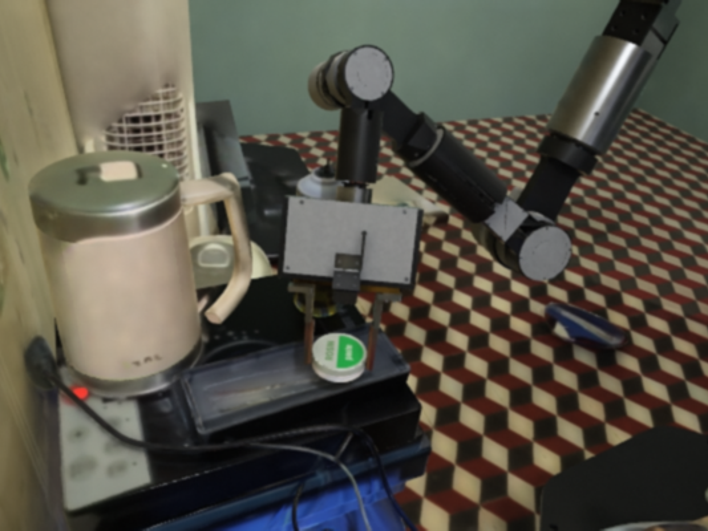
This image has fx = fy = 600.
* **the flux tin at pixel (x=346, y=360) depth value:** 635 mm
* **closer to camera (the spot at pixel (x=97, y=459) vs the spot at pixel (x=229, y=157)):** the spot at pixel (x=97, y=459)
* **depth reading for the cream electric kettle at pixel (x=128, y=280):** 589 mm
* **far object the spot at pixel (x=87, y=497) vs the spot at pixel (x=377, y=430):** the spot at pixel (x=377, y=430)
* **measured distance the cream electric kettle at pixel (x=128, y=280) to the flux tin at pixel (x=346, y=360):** 236 mm
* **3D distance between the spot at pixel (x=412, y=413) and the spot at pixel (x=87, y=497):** 347 mm
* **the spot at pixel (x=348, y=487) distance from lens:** 727 mm
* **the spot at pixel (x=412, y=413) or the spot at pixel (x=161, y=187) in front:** the spot at pixel (x=161, y=187)
